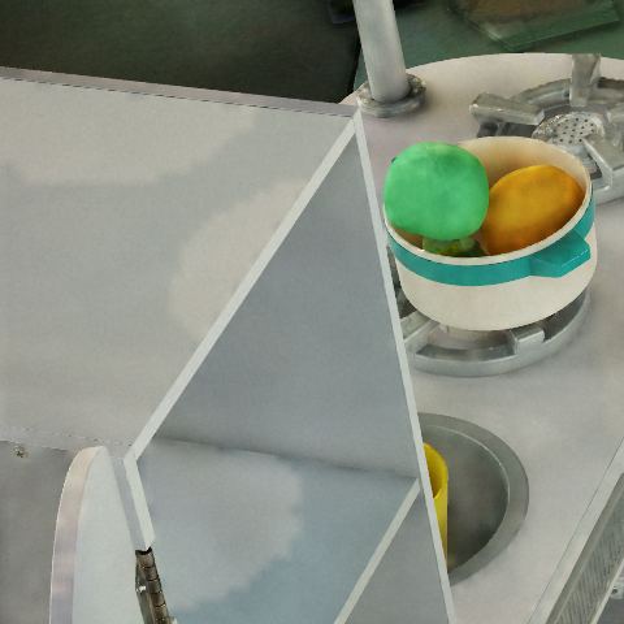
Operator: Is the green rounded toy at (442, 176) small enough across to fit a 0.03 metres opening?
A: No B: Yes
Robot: A
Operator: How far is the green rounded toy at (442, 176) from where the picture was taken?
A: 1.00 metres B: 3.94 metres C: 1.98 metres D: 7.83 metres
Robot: C
